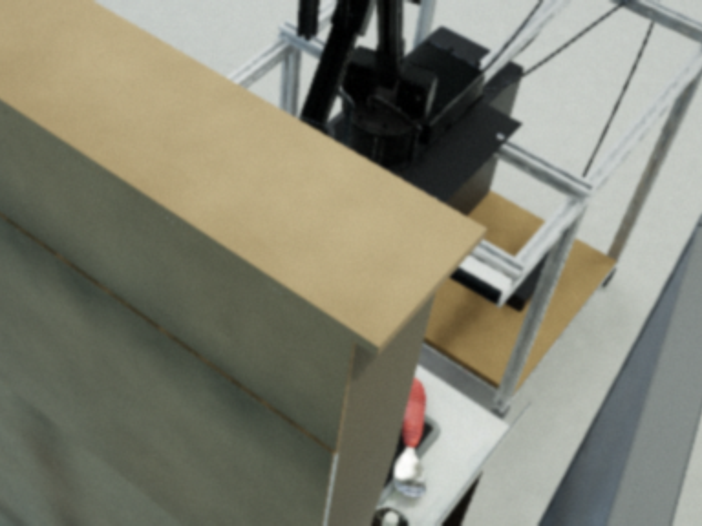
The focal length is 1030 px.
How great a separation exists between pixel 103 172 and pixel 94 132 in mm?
31

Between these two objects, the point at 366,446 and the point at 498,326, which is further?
the point at 498,326

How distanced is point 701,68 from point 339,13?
2.492ft

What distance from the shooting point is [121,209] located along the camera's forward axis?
25.35 inches

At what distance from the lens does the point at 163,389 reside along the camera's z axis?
0.773 meters

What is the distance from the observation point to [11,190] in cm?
73.0

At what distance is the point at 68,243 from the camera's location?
28.57 inches

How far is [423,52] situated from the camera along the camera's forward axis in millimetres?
1242

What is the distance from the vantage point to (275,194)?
623 millimetres

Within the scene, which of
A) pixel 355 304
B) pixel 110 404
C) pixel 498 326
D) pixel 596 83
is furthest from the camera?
pixel 596 83

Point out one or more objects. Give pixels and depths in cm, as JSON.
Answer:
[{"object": "metal utensil", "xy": [415, 408], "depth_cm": 102.2}]

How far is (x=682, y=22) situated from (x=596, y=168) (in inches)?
12.51

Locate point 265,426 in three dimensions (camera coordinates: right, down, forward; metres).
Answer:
(-0.058, 0.111, 0.701)

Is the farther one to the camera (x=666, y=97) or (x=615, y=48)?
(x=615, y=48)

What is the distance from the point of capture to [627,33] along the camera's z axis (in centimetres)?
234.0

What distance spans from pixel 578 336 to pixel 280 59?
0.751 metres

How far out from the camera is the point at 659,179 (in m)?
2.050

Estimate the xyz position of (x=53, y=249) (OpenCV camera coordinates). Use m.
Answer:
(-0.217, -0.010, 0.747)
